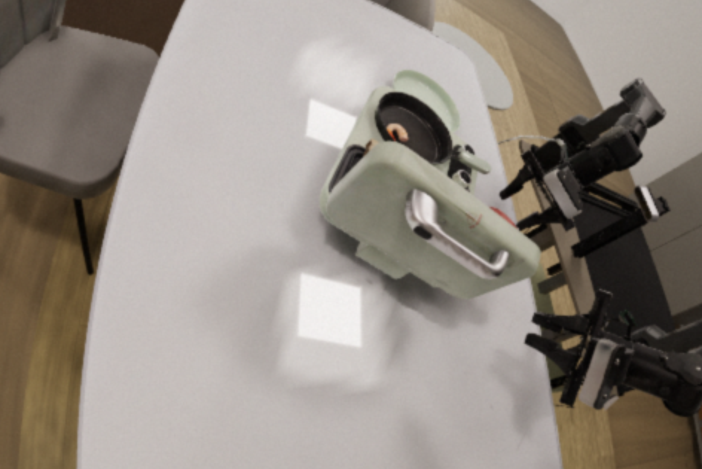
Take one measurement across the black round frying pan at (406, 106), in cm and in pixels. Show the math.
Physical size ≈ 23.3 cm
Edges: (377, 107), (490, 165)
Size in pixels = √((490 - 377)² + (165 - 107)²) = 127 px
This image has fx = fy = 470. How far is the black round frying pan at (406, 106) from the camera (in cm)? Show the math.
Depth = focal length · physical size / size in pixels = 470 · 23.3 / 127 = 86.2 cm
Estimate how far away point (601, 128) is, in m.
1.005
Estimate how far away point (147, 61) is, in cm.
90.1
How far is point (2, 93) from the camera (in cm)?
65.0
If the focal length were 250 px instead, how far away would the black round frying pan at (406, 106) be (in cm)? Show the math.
Depth = focal length · physical size / size in pixels = 250 · 23.3 / 127 = 45.9 cm
